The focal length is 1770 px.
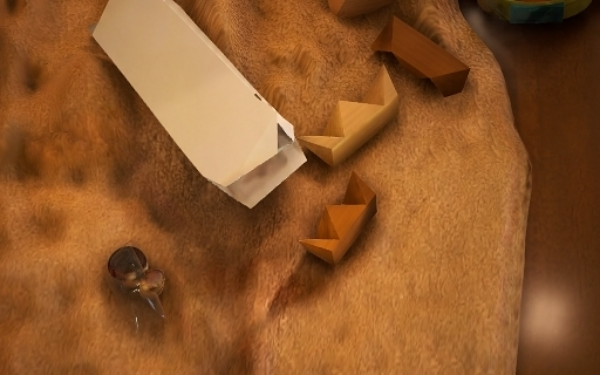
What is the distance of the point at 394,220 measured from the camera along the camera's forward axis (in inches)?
42.00

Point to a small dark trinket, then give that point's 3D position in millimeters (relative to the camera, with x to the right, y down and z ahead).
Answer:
(142, 297), at (-92, 64, 1031)

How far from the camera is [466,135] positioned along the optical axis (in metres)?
1.09

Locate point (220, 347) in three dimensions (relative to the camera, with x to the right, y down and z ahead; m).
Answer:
(-0.046, 0.094, 1.034)

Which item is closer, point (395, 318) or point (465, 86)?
point (395, 318)

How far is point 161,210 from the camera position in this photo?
108.5 cm

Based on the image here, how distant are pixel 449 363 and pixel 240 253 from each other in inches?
5.79

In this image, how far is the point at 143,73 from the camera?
1078mm

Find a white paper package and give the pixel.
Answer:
(250, 154)

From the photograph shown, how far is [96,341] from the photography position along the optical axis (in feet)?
3.38

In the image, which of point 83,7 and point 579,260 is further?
point 83,7

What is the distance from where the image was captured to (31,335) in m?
1.05

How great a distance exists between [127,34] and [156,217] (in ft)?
0.38

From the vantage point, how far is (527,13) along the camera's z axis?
112.1cm

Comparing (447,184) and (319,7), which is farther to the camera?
(319,7)

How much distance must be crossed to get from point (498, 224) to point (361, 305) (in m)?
0.10

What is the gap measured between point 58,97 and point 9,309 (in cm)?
14.0

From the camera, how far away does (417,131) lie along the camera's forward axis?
1098 millimetres

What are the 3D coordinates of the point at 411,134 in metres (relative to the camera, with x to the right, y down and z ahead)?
(0.069, -0.033, 1.098)
